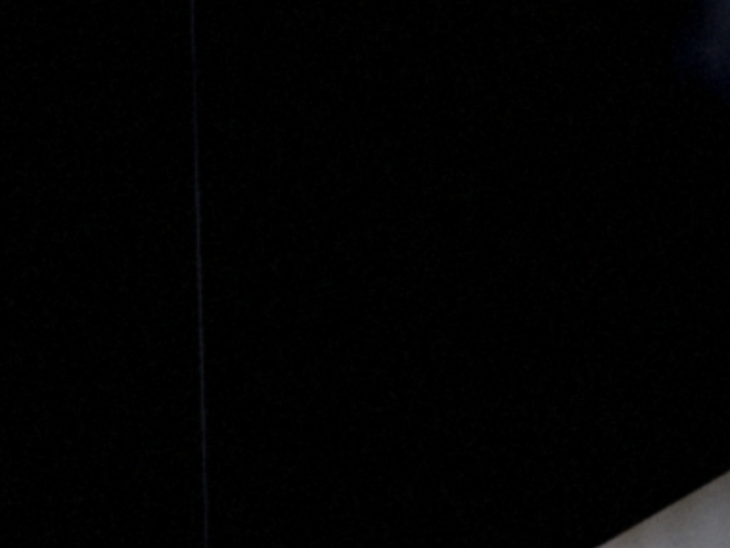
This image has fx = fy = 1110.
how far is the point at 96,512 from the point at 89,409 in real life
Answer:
0.7 ft
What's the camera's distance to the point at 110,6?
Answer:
6.4 ft
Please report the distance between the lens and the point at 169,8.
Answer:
6.7 ft
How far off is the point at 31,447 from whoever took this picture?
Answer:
6.5 ft
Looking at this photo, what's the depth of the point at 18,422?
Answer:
6.4 ft
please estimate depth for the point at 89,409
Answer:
6.8 ft
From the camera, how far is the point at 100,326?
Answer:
6.7 ft
